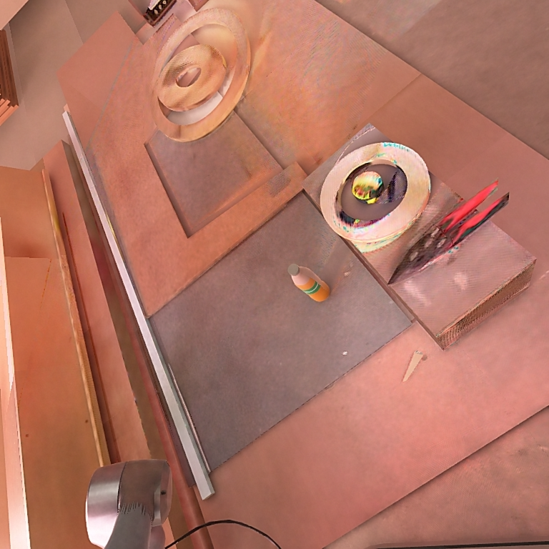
**what depth is the red handled snips @ (424, 250) at
Give it in millimeters. Just the number.**
819

**Farther one, the grey sheet @ (231, 330) or the low brown box @ (459, 301)?**
grey sheet

**depth from camera for the long thin strip @ (200, 471)
Give it in millimeters. Just the number.**
1074

**Checking: how far is the surface at (131, 171) from my camera right now? Give it in millimeters. Just the number.**
1692

**I need the depth offset of the surface at (243, 403) relative to the surface at (512, 302), please. Give it in millimeters. Just the number.**
211

**So how far away from us is the surface at (327, 125) in this picture? Give it in millimeters. Just the number.**
1312

**So how far away from us is the surface at (542, 372) in this picture? Give it in millimeters. Just the number.**
823

